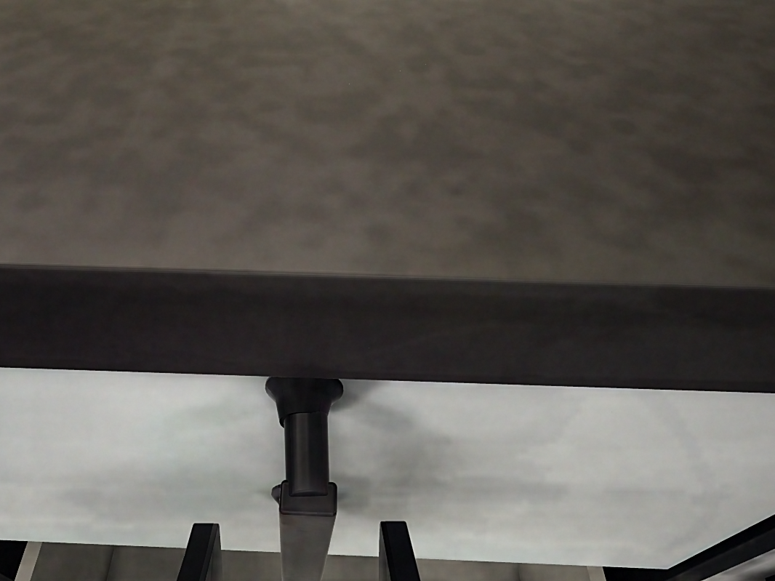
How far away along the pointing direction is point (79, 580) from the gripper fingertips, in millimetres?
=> 159 mm
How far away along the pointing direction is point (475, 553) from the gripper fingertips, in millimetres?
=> 78 mm
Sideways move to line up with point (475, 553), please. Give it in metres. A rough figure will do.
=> Right: 0.07 m
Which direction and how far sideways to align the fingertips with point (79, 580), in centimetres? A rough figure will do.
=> Left: 14 cm
